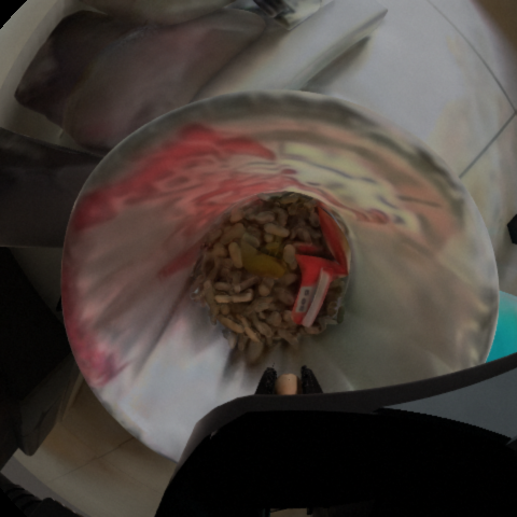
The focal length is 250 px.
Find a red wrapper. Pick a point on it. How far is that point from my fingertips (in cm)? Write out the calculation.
Where the fingertips would meet: pixel (288, 374), depth ≈ 11.4 cm
Red wrapper: pixel (325, 268), depth ≈ 24.8 cm
Ahead = object depth − fingertip depth = 24.8 − 11.4 = 13.4 cm
Right of the fingertips ≈ 4.1 cm
Down from the fingertips ≈ -4.7 cm
Distance = √(ahead² + right² + down²) = √(13.4² + 4.1² + (-4.7)²) = 14.8 cm
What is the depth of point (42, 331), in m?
0.25
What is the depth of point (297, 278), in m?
0.27
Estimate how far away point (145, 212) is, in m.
0.13
